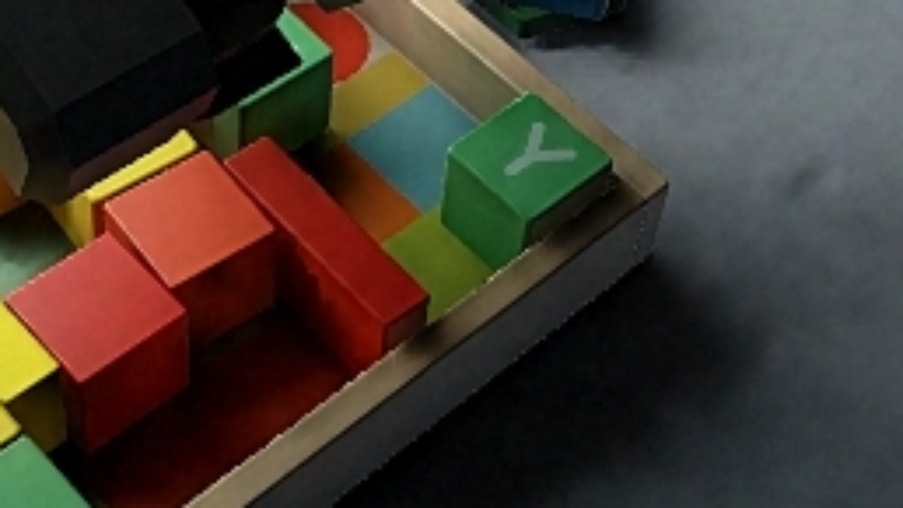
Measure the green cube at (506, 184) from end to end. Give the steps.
Actual size ≈ 4.2 cm
Endpoints: (448, 228), (580, 129)
Apparent size = sqrt((580 - 448)^2 + (228 - 129)^2) = 165 px
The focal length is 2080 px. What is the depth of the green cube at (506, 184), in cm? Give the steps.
Depth = focal length * actual size / apparent size = 2080 * 4.2 / 165 = 52.9 cm
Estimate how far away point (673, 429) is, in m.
0.491
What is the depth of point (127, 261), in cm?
46.4
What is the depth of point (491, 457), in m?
0.480
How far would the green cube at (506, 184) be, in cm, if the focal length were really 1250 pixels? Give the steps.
Depth = focal length * actual size / apparent size = 1250 * 4.2 / 165 = 31.8 cm
